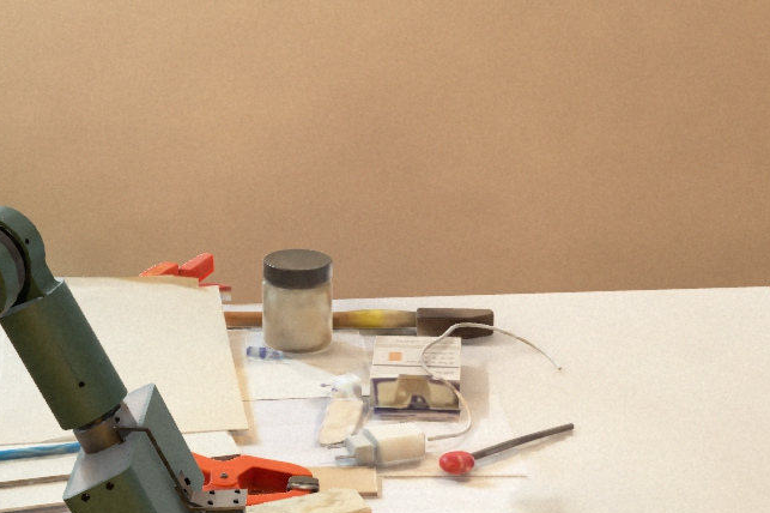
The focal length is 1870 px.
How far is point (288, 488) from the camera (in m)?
1.441
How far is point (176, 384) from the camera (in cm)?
166.6
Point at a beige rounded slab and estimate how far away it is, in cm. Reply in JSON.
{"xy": [334, 421], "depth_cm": 160.3}
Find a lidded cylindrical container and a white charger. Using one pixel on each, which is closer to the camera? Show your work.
Lidded cylindrical container: pixel (311, 321), depth ~ 176.2 cm
White charger: pixel (386, 439), depth ~ 153.4 cm
Compare the depths: 153.4 < 176.2
Closer to the camera: white charger
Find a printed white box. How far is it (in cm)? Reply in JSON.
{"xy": [399, 360], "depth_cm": 168.6}
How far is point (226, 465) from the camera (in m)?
1.470
